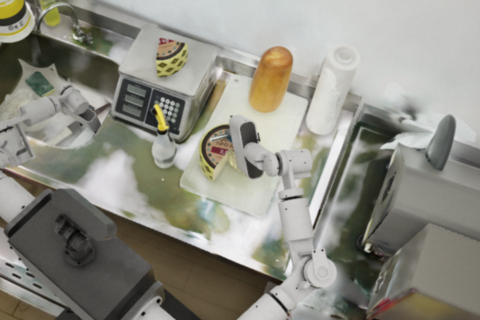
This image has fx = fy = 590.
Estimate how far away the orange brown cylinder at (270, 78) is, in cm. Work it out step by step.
True size ≈ 12.0 cm
Edges: (254, 74), (288, 84)
Size in pixels = √((288 − 254)² + (84 − 74)²) = 35 px
Depth = focal length × true size ÷ size in pixels = 590 × 12.0 ÷ 35 = 202.3 cm
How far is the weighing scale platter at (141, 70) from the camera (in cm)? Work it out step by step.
True size ≈ 29.1 cm
Edges: (130, 47), (206, 74)
Size in pixels = √((206 − 130)² + (74 − 47)²) = 81 px
Depth = focal length × true size ÷ size in pixels = 590 × 29.1 ÷ 81 = 212.0 cm
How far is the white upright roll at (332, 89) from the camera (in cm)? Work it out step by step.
True size ≈ 10.2 cm
Edges: (317, 84), (347, 94)
Size in pixels = √((347 − 317)² + (94 − 84)²) = 32 px
Depth = focal length × true size ÷ size in pixels = 590 × 10.2 ÷ 32 = 188.1 cm
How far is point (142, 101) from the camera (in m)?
2.080
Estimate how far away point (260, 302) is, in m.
1.321
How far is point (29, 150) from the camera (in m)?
1.921
